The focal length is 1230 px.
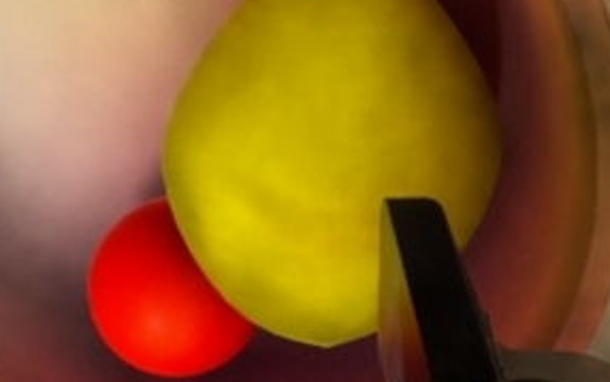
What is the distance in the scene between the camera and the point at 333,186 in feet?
0.49

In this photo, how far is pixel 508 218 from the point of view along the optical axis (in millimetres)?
172

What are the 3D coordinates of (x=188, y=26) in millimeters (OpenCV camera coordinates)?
(-18, -25, 188)

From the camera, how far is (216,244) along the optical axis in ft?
0.52

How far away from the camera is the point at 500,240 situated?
0.17m

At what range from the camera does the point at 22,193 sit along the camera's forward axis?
0.20 metres

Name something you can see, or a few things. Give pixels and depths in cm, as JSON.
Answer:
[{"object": "lemon", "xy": [359, 62], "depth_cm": 14.7}]

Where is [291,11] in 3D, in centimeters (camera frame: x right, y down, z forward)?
(-0.2, -2.2, 14.9)

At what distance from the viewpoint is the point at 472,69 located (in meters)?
0.16

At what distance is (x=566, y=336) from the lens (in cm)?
14.9

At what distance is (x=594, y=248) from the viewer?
5.66 inches
